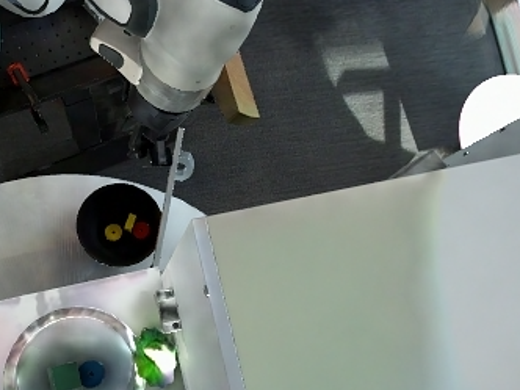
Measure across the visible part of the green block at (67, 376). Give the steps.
Real size ≈ 3.6 cm
Edge pixels: (50, 381), (79, 374)
Size in pixels = √((79 - 50)² + (381 - 374)²) = 30 px
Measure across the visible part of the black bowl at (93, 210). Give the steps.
Real size ≈ 17.3 cm
Edge pixels: (119, 183), (119, 267)
Size in pixels = 267 - 183 = 84 px
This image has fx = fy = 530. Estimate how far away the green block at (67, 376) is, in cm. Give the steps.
Depth = focal length · real size / size in pixels = 530 · 3.6 / 30 = 63.6 cm
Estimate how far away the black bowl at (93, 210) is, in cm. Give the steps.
Depth = focal length · real size / size in pixels = 530 · 17.3 / 84 = 109.2 cm
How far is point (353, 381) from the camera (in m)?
0.322
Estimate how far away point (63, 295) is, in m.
0.664
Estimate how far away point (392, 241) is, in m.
0.342
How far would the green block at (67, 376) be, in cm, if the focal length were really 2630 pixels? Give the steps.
Depth = focal length · real size / size in pixels = 2630 · 3.6 / 30 = 315.6 cm
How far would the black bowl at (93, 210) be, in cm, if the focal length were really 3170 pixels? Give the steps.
Depth = focal length · real size / size in pixels = 3170 · 17.3 / 84 = 652.9 cm
